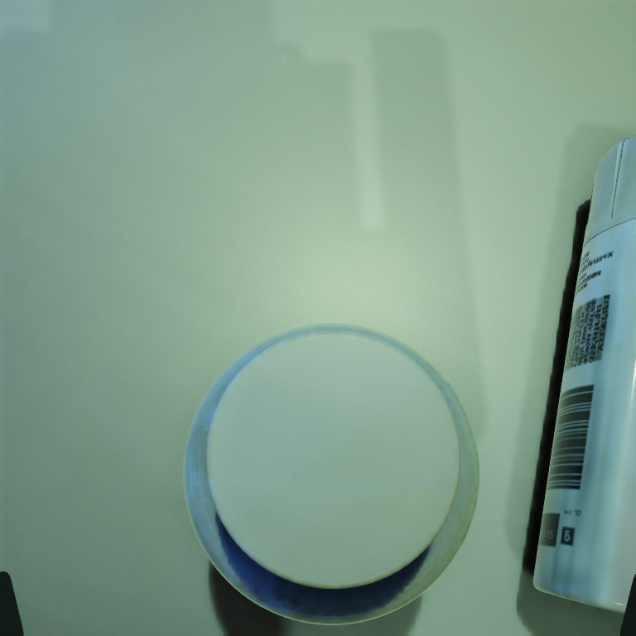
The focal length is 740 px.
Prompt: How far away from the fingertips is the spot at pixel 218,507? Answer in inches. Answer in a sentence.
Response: The spot at pixel 218,507 is located 1 inch from the end effector's fingertips.

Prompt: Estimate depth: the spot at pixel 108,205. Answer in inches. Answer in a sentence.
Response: The spot at pixel 108,205 sits 9 inches from the camera.

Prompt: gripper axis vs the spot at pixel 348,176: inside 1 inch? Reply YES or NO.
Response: YES.

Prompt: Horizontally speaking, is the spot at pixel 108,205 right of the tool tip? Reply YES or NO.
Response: NO.

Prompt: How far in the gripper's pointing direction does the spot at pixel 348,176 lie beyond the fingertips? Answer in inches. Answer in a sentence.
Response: The axial distance from the jaws to the spot at pixel 348,176 is 6 inches.

